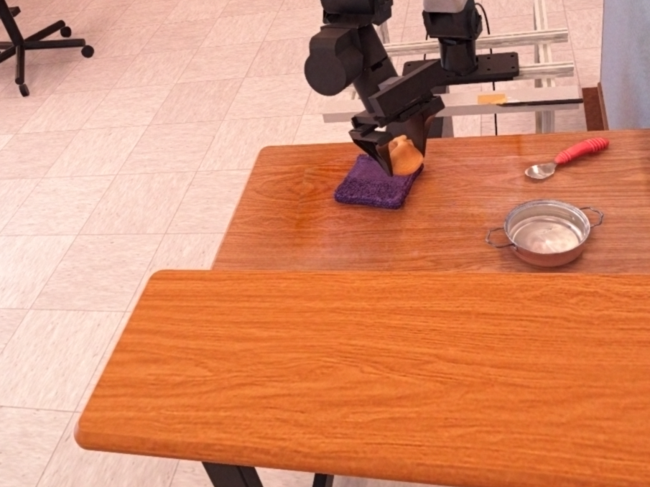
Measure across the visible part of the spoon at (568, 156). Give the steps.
Actual size ~ 12.6 cm
Edge pixels: (529, 176), (605, 139)
Apparent size = sqrt((605 - 529)**2 + (176 - 139)**2) = 85 px
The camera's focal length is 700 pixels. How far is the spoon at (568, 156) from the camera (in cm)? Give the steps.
Distance from the camera = focal length * actual size / apparent size = 700 * 12.6 / 85 = 103.8 cm
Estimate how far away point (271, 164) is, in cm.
116.0
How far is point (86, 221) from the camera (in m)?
2.247
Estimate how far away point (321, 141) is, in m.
2.320
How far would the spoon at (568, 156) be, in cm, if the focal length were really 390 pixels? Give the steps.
Distance from the camera = focal length * actual size / apparent size = 390 * 12.6 / 85 = 57.8 cm
